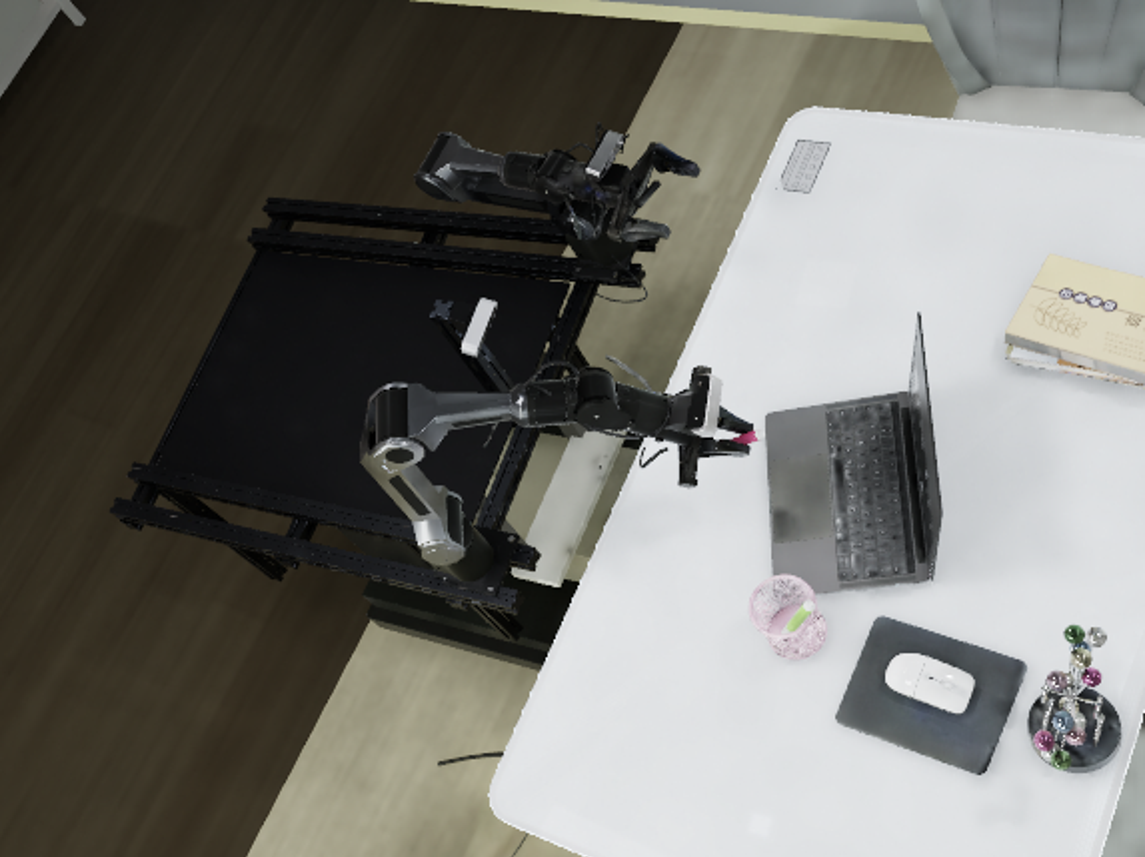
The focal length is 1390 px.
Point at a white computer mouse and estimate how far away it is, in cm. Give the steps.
Position in the image: (956, 692)
Edges: (889, 666), (970, 696)
Span in pixels = sqrt((970 - 889)^2 + (696 - 666)^2) = 86 px
Physical span: about 10.4 cm
Depth = focal length * physical span / span in pixels = 1390 * 10.4 / 86 = 168.1 cm
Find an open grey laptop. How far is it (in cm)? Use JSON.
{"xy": [878, 510], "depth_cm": 189.1}
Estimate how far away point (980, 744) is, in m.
1.707
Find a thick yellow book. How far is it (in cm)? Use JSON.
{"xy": [1112, 310], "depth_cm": 183.7}
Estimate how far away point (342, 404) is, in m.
2.410
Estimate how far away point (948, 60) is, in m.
2.443
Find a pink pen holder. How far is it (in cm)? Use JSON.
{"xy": [810, 632], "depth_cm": 185.6}
